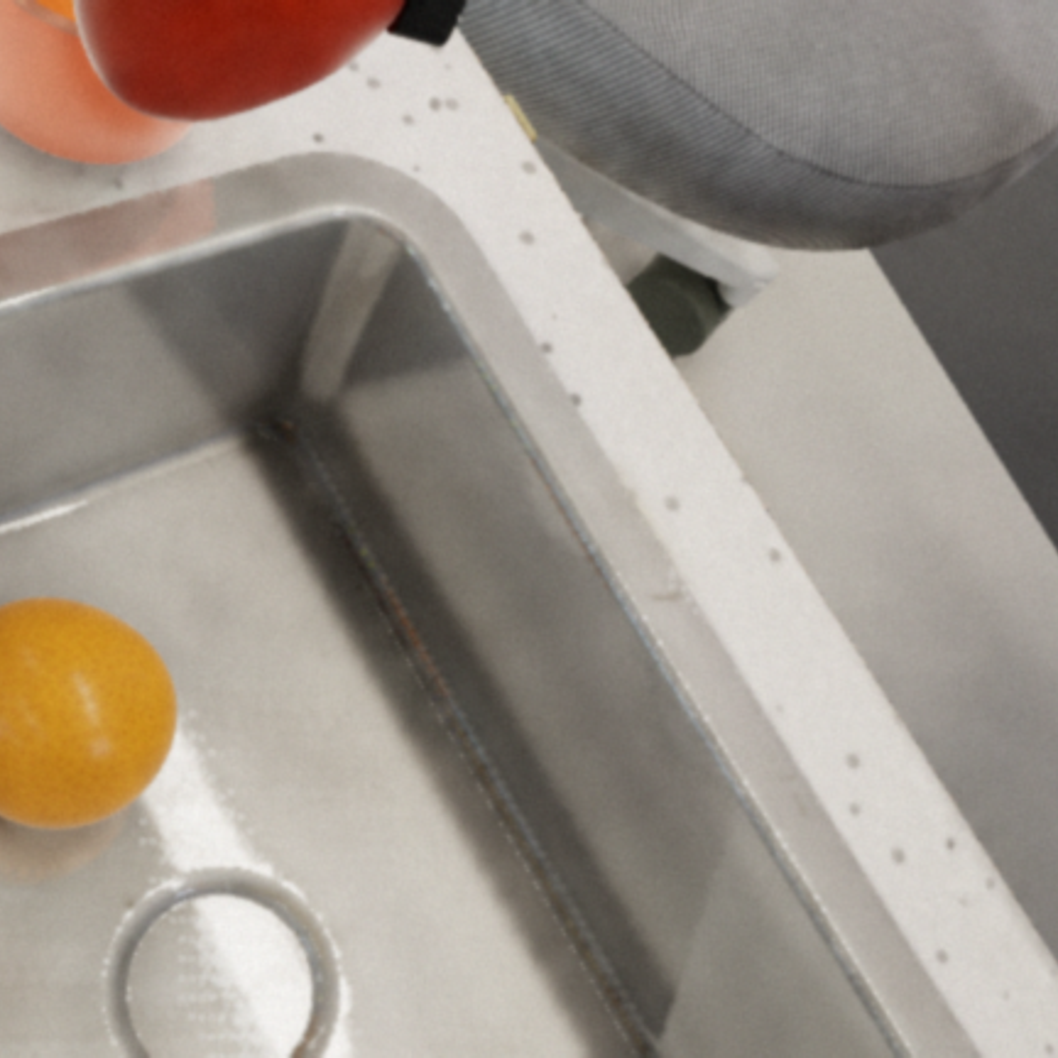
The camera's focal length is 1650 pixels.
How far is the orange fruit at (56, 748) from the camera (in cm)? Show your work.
Actual span ≈ 4.1 cm
Edge pixels: (56, 597), (56, 830)
Apparent span = 830 − 597 = 233 px
Distance from the camera = focal length × actual span / apparent span = 1650 × 4.1 / 233 = 29.0 cm
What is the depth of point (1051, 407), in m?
1.181
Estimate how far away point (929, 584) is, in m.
1.071
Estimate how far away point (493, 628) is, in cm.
33.4
